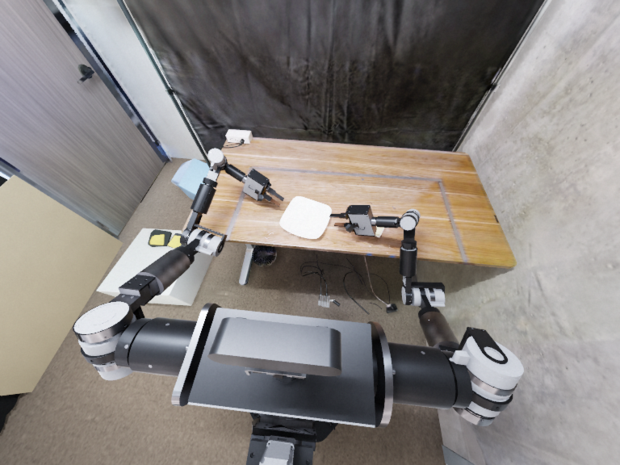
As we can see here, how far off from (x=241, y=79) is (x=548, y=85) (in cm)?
131.0

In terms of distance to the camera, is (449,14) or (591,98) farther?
(449,14)

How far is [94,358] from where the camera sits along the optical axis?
18.20 inches

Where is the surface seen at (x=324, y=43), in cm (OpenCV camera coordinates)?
(6.4, -80.5, 89.4)

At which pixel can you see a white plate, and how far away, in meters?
(305, 215), 1.001 meters

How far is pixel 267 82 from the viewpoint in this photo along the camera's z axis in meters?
1.02

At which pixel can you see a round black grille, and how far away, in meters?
(263,254), 1.757 meters

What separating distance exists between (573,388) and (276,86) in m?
1.63

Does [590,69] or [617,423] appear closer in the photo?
[617,423]

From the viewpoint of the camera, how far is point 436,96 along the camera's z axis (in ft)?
3.44

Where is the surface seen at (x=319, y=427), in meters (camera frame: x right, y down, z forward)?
(0.046, 0.957, 1.028)

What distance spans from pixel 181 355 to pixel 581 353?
1.16 m

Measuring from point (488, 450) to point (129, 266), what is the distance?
2.24 metres

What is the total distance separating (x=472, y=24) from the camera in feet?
2.74

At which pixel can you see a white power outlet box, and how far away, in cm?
(232, 134), 124.8 cm

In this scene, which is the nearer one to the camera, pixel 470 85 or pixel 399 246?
pixel 399 246

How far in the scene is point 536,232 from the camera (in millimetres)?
832

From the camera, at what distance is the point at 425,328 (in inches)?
27.34

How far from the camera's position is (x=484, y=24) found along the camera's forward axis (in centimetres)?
83.6

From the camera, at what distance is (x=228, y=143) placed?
127.8cm
